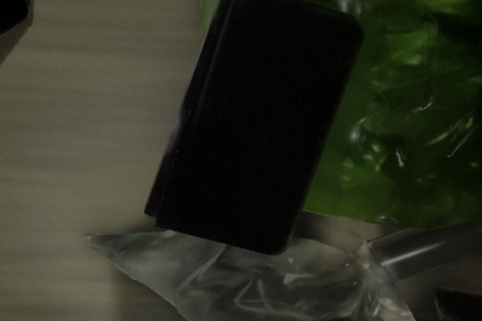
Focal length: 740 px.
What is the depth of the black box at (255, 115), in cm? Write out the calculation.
Real span ≈ 15.3 cm
Endpoints: (212, 240), (297, 0)
Span in the image = √((297 − 212)² + (240 − 0)²) = 255 px
Distance = focal length × real span / span in the image = 740 × 15.3 / 255 = 44.4 cm
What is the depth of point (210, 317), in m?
0.505
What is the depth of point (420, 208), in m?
0.476
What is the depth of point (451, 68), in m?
0.447
